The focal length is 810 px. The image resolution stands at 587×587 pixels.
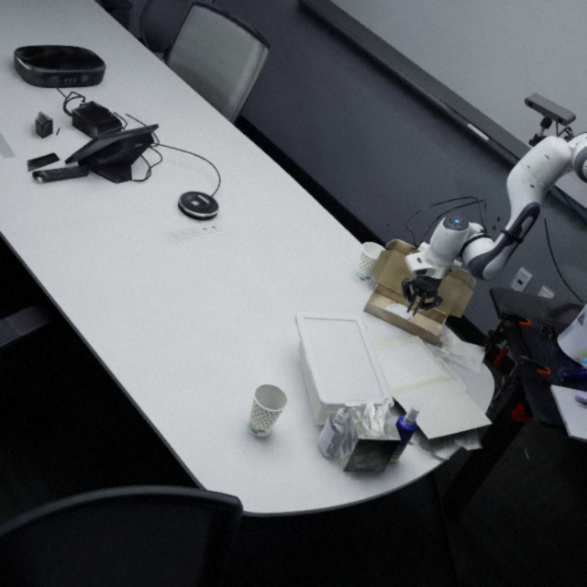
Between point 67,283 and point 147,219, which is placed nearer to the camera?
point 67,283

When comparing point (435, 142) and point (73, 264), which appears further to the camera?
point (435, 142)

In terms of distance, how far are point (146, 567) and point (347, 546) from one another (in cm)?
139.9

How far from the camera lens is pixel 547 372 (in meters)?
2.300

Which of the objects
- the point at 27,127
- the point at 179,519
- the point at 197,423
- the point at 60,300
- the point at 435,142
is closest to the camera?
the point at 179,519

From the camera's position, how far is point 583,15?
119.58 inches

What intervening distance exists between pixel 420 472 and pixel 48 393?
142.5 cm

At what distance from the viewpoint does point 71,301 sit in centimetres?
218.9

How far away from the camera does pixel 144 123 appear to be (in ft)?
9.960

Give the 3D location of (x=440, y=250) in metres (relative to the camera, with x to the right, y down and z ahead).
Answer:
(0.407, -0.118, 2.230)

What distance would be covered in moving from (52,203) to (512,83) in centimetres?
193.6

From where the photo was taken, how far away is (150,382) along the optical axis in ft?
6.716

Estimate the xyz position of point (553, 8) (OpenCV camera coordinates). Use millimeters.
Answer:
(1006, -1102, 3124)

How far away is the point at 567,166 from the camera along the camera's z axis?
2.118 meters

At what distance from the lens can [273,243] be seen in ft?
8.797

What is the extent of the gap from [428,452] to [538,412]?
323 mm

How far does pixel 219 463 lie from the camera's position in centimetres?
191.5
